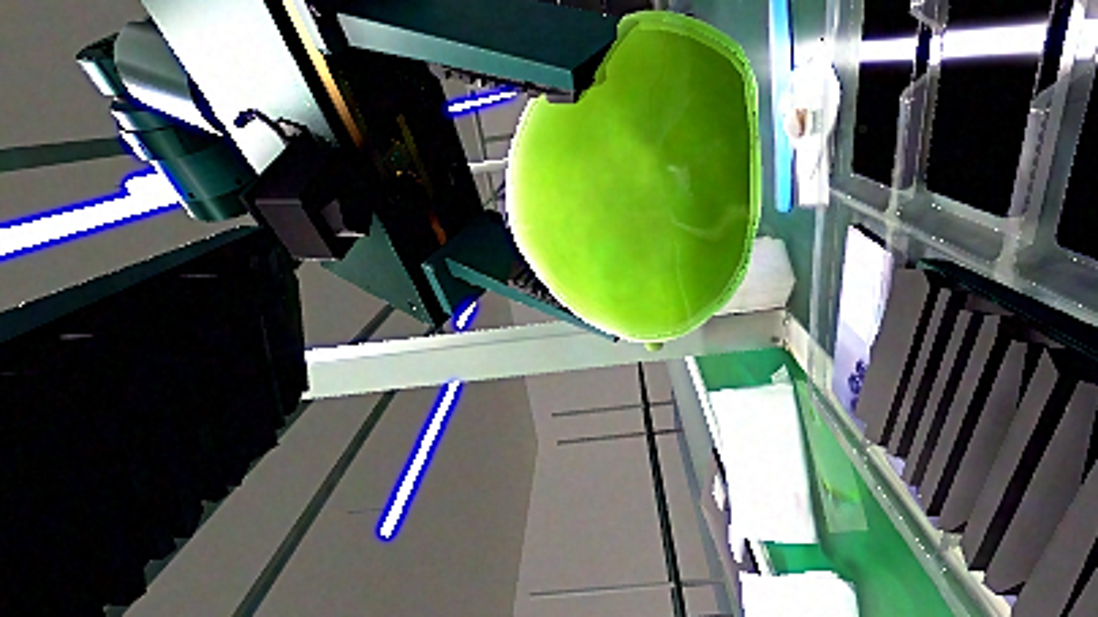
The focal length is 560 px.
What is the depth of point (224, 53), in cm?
17.5
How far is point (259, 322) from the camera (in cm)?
6.6
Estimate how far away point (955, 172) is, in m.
0.31
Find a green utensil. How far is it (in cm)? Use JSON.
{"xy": [672, 191], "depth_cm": 10.9}
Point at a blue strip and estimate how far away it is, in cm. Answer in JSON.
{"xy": [781, 28], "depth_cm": 58.0}
